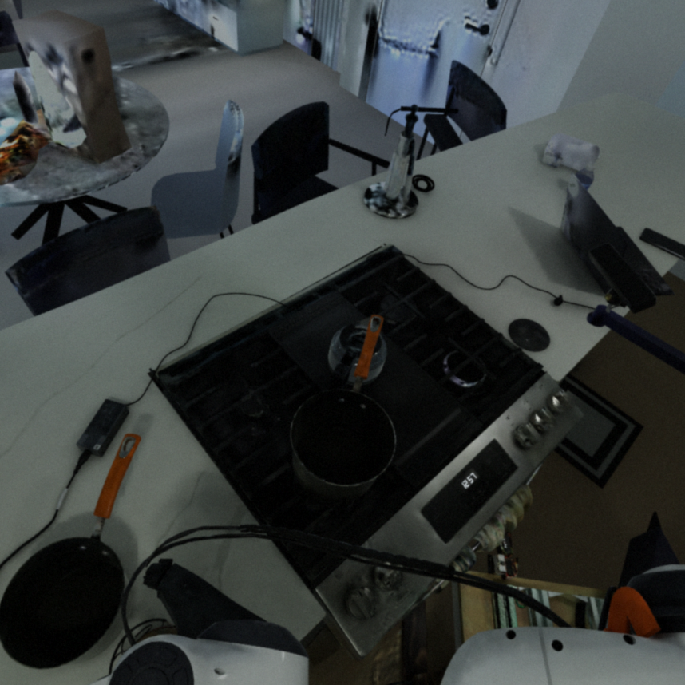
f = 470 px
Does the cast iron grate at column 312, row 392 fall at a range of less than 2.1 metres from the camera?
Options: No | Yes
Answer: Yes
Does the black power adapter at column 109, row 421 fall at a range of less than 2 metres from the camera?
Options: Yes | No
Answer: Yes
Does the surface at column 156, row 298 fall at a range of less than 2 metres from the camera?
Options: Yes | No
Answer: Yes
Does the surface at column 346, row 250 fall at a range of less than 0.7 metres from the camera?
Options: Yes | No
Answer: No
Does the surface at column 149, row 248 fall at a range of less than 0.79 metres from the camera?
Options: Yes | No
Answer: No
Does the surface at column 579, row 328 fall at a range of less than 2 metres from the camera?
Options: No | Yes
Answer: Yes
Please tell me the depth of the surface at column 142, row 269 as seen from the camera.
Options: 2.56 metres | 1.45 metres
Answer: 1.45 metres
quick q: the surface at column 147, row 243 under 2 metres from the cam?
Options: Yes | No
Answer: Yes
